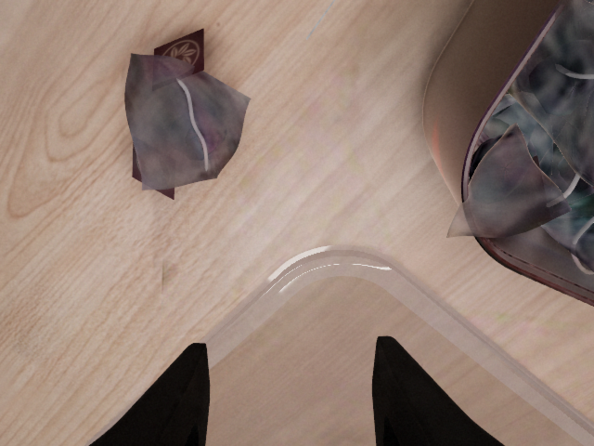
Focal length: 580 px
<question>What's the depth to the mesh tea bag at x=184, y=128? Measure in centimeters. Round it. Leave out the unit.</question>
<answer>21</answer>
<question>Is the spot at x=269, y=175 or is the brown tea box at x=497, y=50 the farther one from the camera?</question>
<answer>spot at x=269, y=175</answer>
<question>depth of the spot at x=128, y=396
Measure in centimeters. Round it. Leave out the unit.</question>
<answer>32</answer>
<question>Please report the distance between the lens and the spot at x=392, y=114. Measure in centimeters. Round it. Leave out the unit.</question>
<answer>23</answer>
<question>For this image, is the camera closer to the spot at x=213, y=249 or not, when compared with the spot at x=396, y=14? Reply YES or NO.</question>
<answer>NO</answer>
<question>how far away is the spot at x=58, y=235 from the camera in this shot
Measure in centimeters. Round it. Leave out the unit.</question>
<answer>26</answer>
